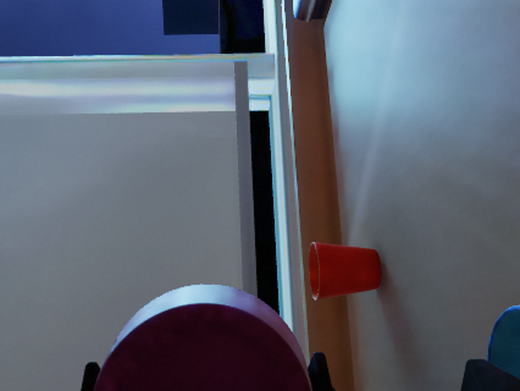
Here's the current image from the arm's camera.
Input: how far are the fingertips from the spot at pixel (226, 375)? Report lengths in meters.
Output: About 0.026 m.
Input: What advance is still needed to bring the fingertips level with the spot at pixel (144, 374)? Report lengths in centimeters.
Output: About 2.2 cm.
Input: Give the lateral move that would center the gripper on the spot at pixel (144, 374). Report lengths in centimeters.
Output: 1.5 cm left.
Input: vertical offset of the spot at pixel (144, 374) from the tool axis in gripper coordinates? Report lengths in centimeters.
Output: 1.4 cm down.
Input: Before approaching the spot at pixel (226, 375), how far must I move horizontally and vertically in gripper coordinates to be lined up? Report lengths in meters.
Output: 0.004 m right and 0.015 m down.
